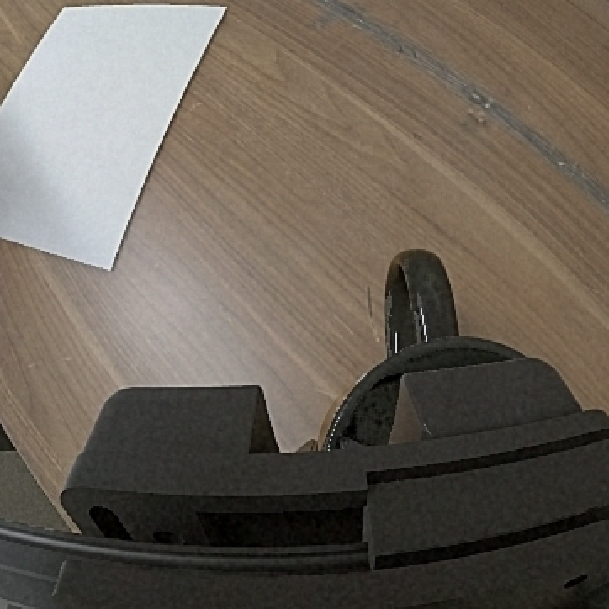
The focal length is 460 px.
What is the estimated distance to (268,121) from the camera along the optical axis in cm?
34.2

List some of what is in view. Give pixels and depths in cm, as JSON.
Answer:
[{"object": "white paper", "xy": [93, 174], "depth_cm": 34.1}]

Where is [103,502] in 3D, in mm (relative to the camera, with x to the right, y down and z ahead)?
(-20, 20, 40)

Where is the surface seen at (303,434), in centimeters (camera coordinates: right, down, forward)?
(-0.1, 8.6, 29.1)

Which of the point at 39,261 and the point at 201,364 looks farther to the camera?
the point at 39,261

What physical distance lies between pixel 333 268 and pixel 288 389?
88 mm

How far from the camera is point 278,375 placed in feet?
0.984

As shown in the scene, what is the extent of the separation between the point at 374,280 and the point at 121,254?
189mm

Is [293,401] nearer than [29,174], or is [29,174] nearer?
[293,401]

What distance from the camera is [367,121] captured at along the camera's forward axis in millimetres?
336

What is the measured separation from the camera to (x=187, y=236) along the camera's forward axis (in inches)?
12.82

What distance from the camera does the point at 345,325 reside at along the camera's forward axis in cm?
30.4

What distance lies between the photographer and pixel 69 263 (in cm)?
32.8

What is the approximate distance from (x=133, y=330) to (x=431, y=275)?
22.7 centimetres

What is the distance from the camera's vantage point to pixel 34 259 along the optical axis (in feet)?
1.088

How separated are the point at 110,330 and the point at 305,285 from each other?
0.147 metres

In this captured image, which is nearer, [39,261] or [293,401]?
[293,401]

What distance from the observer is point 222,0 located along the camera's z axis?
0.379 meters
